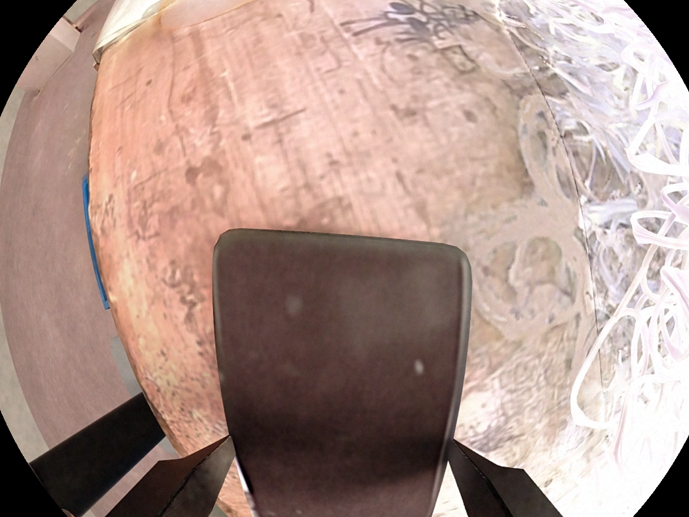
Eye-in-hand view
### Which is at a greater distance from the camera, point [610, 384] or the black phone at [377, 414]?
point [610, 384]

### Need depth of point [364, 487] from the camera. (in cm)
around 6.7 centimeters

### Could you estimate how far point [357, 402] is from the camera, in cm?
around 6.8 centimeters

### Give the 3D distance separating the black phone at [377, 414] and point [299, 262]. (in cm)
around 5.0 centimeters

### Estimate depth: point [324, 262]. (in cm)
around 6.9 centimeters

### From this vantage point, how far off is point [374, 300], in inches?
around 2.7 inches

